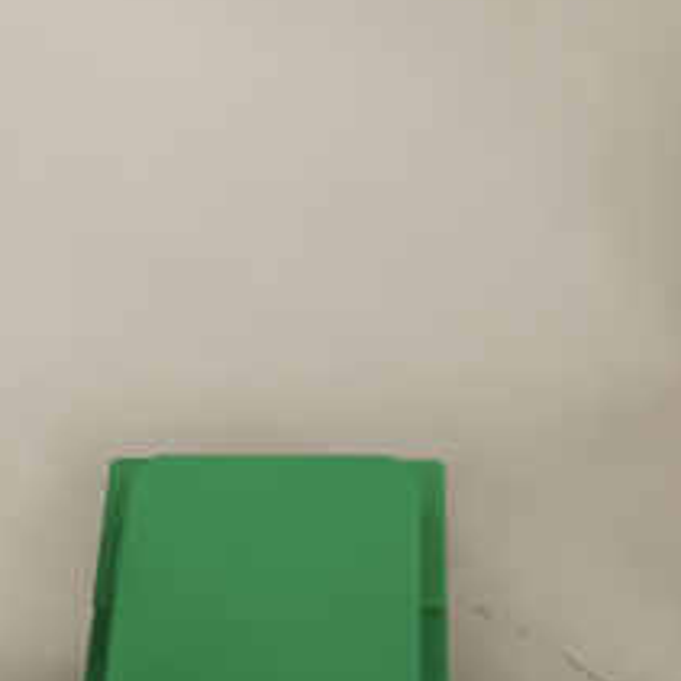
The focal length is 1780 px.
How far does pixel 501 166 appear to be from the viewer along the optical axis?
245 millimetres

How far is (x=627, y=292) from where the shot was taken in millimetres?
232

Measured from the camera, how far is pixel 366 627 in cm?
15.7

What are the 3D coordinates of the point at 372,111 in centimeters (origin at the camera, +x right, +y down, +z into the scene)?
(0.5, -3.2, 25.1)

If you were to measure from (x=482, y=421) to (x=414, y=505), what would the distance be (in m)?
0.058

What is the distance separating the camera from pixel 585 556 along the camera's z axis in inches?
8.25

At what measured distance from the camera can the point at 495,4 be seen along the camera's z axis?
26.3 cm

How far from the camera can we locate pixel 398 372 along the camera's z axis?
0.225 metres

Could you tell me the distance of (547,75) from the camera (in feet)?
0.835

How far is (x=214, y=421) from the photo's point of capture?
22.1 cm

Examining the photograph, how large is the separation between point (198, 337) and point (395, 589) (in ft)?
0.252

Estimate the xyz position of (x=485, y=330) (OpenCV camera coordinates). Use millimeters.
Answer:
(19, -1, 228)

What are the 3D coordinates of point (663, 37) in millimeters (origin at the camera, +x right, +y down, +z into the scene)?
(48, -45, 259)

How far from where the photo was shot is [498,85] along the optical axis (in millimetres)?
254

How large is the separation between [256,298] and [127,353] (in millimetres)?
18
